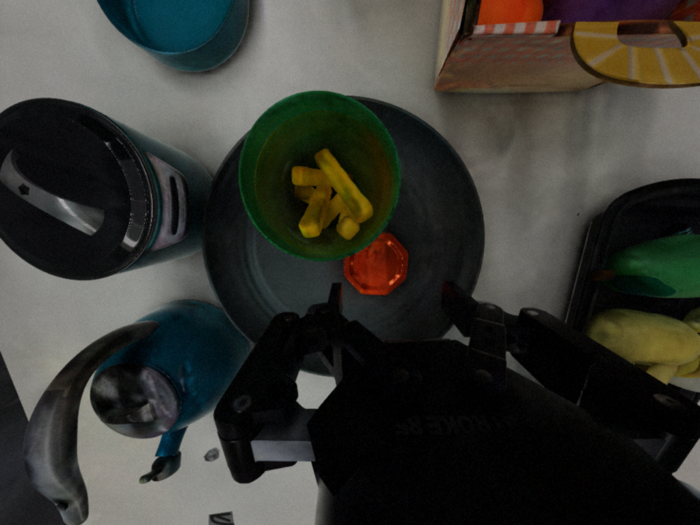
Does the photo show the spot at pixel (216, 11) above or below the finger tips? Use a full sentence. In the photo, the spot at pixel (216, 11) is above the finger tips.
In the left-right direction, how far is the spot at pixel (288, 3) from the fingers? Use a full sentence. Relative to the jaws, the side-to-side position of the spot at pixel (288, 3) is 3.4 in left.
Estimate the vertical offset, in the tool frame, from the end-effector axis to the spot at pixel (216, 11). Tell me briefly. Move the gripper 8.7 in up.
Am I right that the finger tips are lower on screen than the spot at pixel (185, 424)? No.
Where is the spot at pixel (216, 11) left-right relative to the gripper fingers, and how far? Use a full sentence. Measured sideways from the fingers, the position of the spot at pixel (216, 11) is 5.9 in left.
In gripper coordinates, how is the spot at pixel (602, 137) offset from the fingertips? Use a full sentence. My fingers reach the spot at pixel (602, 137) once I move 8.5 in right, 4.8 in up and 3.4 in forward.
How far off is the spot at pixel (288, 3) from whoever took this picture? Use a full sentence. The camera depth at the spot at pixel (288, 3) is 7.6 in.
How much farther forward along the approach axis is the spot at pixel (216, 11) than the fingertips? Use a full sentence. Along the tool axis, the spot at pixel (216, 11) sits beyond the tool tip by 3.8 in.
